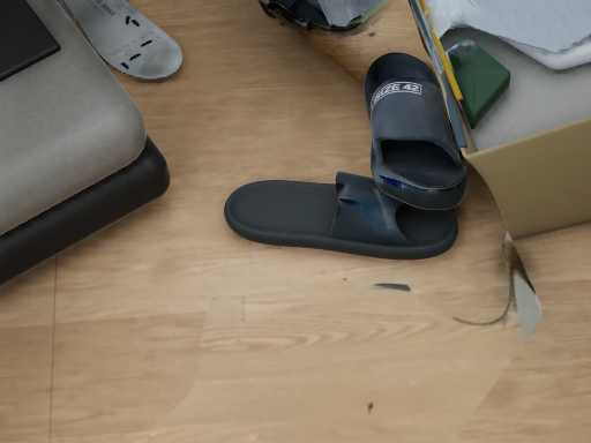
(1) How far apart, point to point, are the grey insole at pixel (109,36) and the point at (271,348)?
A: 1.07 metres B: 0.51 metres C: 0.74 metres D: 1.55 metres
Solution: B
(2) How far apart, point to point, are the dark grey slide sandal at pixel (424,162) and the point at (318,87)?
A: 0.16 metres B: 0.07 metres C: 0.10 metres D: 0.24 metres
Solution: D
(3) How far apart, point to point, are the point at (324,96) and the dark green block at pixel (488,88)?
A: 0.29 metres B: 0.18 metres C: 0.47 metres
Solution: A
